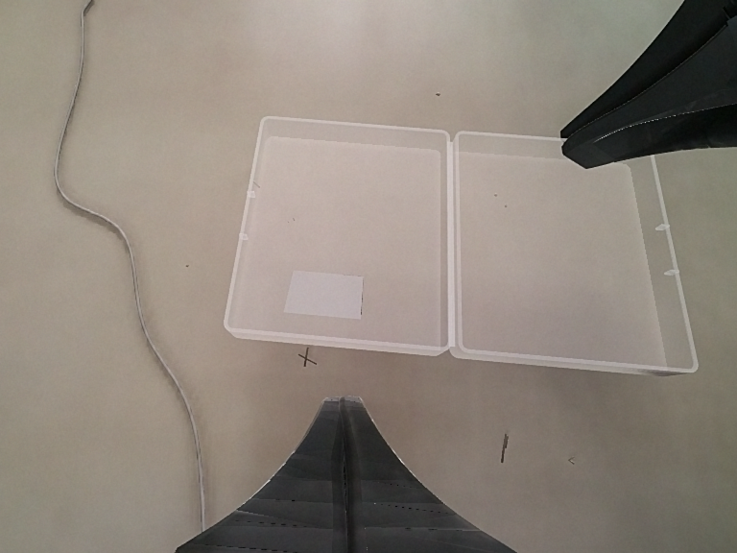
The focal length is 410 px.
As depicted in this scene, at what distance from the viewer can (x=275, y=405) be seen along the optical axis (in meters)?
0.200

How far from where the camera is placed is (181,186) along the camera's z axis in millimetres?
235

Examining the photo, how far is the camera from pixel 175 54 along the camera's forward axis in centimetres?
26.7

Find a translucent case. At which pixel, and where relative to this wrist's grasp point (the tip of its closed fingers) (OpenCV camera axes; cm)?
(542, 274), offset (8.7, -4.5, 7.7)

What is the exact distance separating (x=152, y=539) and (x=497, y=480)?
0.161m

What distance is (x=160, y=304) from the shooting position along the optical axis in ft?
0.690

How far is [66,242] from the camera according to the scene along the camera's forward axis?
0.709 ft

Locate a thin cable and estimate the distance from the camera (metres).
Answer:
[134,282], 0.210 metres

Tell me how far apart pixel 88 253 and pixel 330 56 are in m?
0.200

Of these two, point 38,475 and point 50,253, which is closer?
point 38,475

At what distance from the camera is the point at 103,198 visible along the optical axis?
22.7cm

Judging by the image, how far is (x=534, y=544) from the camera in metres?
0.193

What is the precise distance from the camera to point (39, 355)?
0.195 m

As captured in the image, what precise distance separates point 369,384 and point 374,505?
0.144m

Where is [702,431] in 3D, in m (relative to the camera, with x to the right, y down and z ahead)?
(0.164, 0.077, 0.218)

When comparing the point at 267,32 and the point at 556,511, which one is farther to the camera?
the point at 267,32

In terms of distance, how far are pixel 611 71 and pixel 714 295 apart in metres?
0.161

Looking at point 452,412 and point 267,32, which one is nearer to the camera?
point 452,412

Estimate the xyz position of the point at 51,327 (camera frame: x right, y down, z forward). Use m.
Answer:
(-0.168, 0.027, 0.200)
